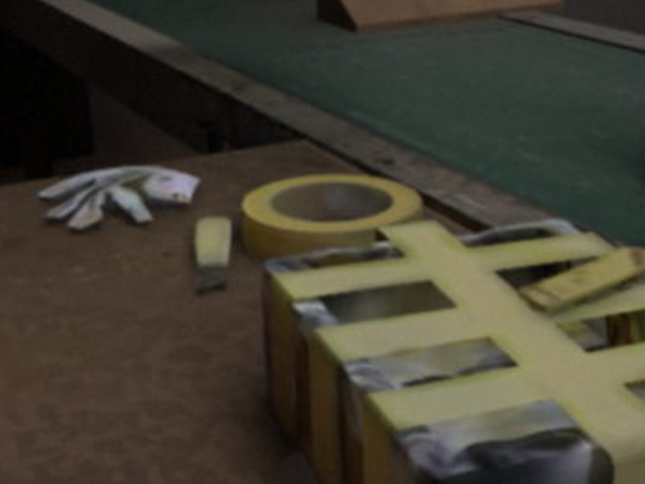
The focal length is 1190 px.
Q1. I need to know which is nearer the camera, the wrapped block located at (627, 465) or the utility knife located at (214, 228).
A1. The wrapped block.

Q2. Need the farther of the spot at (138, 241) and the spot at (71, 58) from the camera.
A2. The spot at (71, 58).

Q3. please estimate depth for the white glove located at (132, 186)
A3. 80.8 centimetres.

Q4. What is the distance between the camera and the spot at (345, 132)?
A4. 95.4 centimetres.

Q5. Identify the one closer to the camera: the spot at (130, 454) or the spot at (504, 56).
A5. The spot at (130, 454).

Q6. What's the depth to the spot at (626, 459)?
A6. 36.3 centimetres.

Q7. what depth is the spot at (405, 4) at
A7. 142.4 centimetres.

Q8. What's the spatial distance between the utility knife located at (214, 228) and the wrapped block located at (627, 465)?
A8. 41.9 centimetres.

